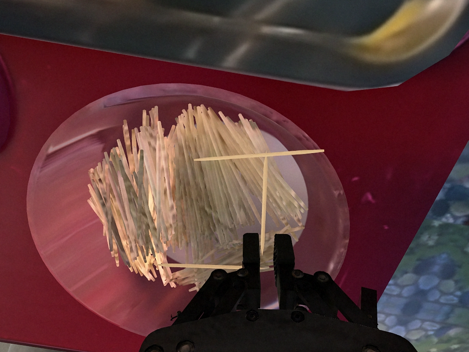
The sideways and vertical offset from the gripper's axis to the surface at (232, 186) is 0.018 meters to the left and 0.027 meters up.
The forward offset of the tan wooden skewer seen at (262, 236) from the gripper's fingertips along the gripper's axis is 0.010 meters.
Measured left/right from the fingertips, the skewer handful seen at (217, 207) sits 0.025 meters to the left.
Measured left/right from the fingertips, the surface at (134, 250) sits 0.071 meters to the left.
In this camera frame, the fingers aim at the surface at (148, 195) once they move up.
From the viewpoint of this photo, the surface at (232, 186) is 0.170 meters away.
